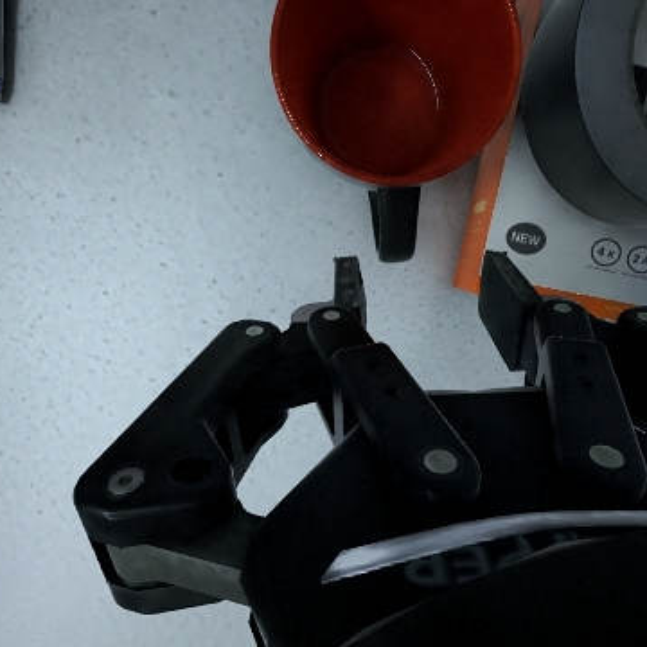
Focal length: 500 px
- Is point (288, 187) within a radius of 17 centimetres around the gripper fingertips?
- Yes
